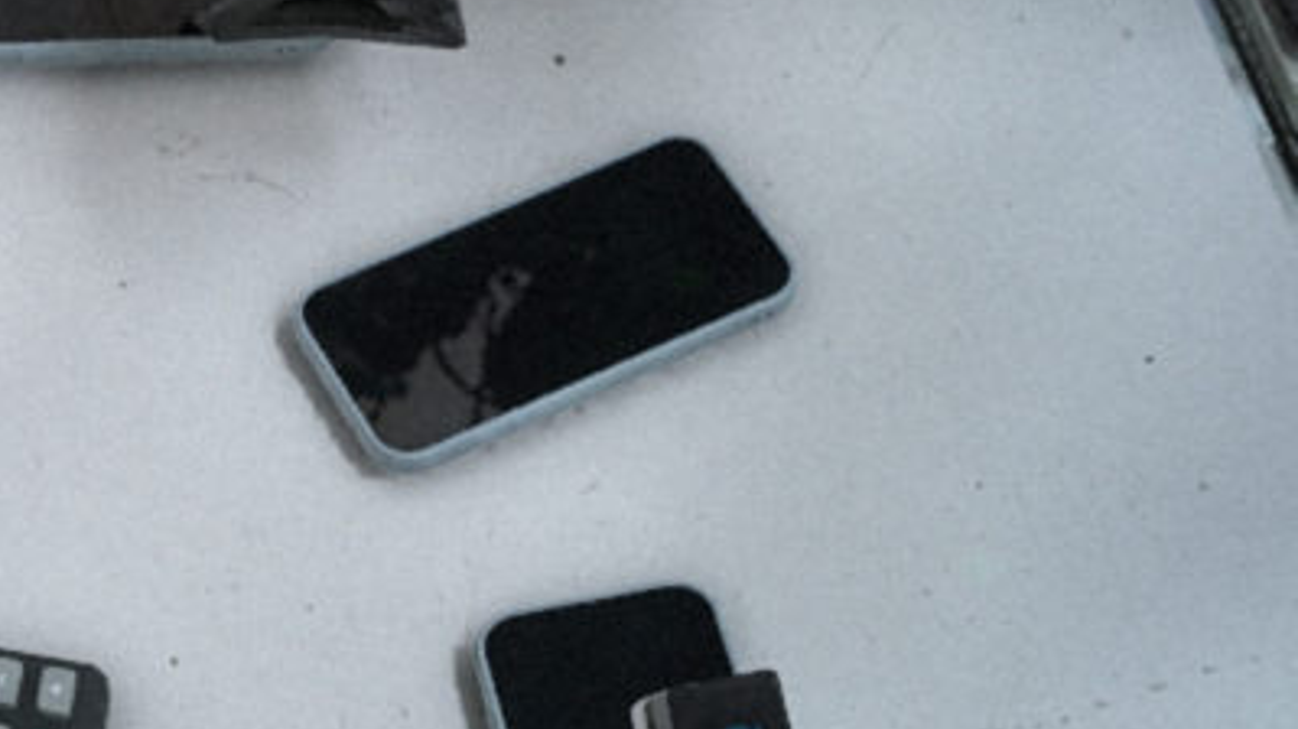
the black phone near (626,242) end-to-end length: 14 centimeters
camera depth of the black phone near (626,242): 131 centimeters
